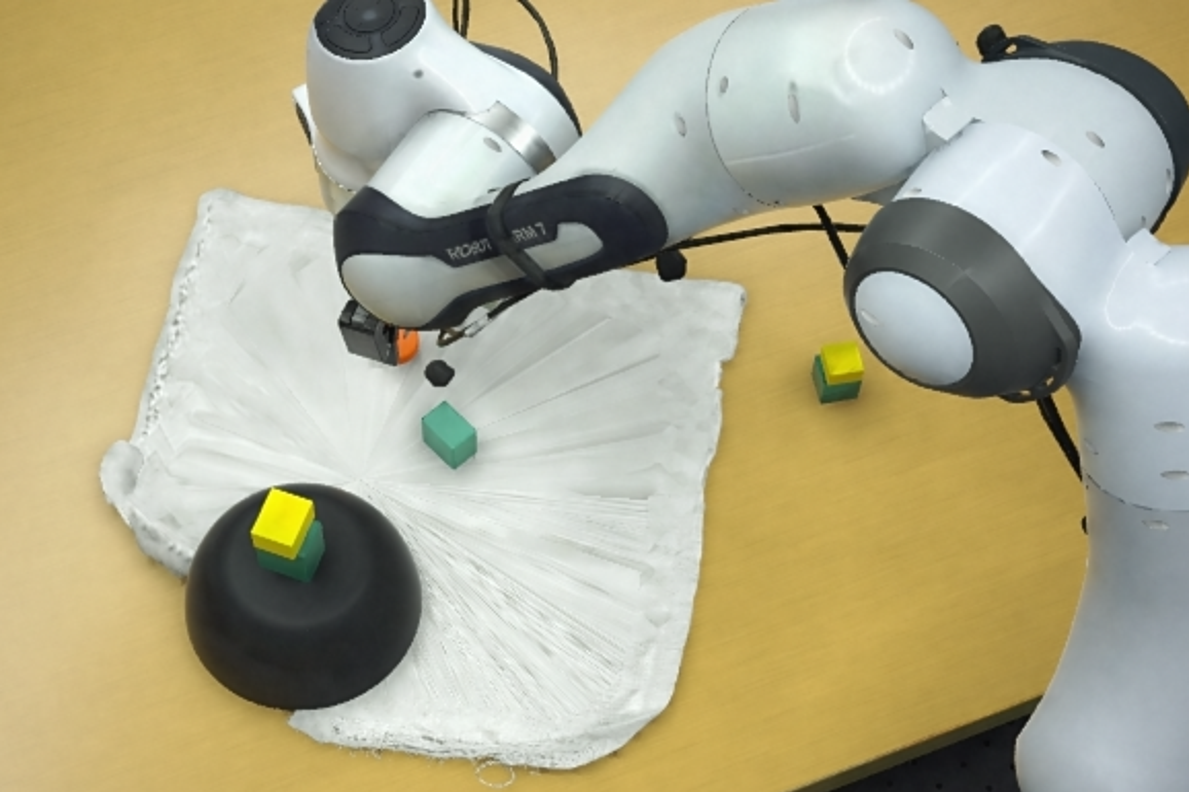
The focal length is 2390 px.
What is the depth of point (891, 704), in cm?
166.7
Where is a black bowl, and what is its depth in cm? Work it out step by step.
Position in the image: (229, 599)
Opposite edges: (185, 596), (421, 596)
Size in pixels = 421 - 185 = 236 px
True size ~ 16.3 cm
Distance = focal length * true size / size in pixels = 2390 * 16.3 / 236 = 165.1 cm
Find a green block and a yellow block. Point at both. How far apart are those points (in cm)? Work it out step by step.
Green block: pixel (311, 550), depth ~ 159.7 cm
Yellow block: pixel (280, 515), depth ~ 157.7 cm
Difference in the image plane ~ 3.0 cm
Depth difference = 159.7 - 157.7 = 2.0 cm
Distance = sqrt(difference in the image plane**2 + depth difference**2) = sqrt(3.0**2 + 2.0**2) = 3.6 cm
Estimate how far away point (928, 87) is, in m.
1.19
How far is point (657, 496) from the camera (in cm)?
173.8
